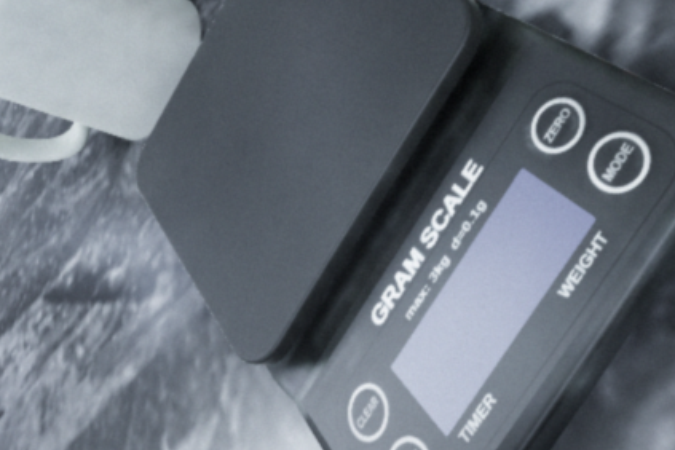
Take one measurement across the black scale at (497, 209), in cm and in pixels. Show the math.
Actual size ≈ 12.8 cm
Edge pixels: (300, 411), (518, 19)
Size in pixels = √((518 - 300)² + (411 - 19)²) = 449 px
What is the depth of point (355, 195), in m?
0.202
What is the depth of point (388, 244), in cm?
20.6
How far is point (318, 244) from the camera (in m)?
0.206
